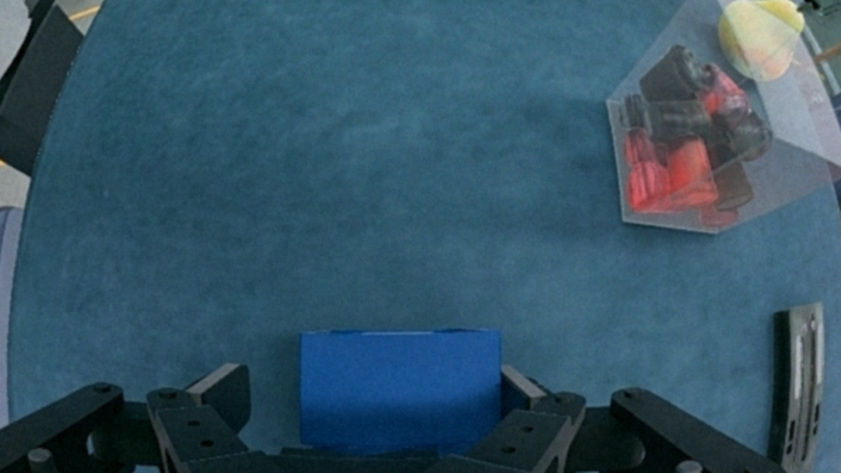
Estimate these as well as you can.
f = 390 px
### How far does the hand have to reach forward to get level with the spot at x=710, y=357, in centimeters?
About 3.1 centimeters, forward only.

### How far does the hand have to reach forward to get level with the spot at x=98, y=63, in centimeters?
About 7.8 centimeters, forward only.

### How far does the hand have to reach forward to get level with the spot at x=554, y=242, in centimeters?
About 4.7 centimeters, forward only.

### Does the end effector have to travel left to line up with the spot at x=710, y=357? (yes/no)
no

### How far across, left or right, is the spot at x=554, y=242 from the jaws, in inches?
Probably 3.7 inches right.

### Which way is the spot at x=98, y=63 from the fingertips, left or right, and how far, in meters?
For the spot at x=98, y=63: 0.215 meters left.

